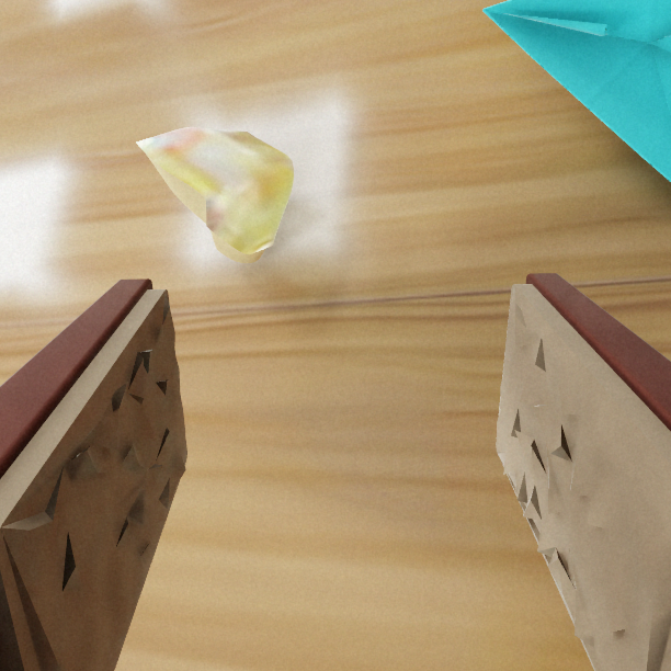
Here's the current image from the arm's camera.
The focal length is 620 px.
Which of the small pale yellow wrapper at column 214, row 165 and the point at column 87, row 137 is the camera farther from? the point at column 87, row 137
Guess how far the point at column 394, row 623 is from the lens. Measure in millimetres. 214 millimetres
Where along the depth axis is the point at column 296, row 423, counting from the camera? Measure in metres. 0.255 metres
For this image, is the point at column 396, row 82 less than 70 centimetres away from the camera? yes
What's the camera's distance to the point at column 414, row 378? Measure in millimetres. 242 millimetres
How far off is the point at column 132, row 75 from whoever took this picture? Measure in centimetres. 38.3 centimetres
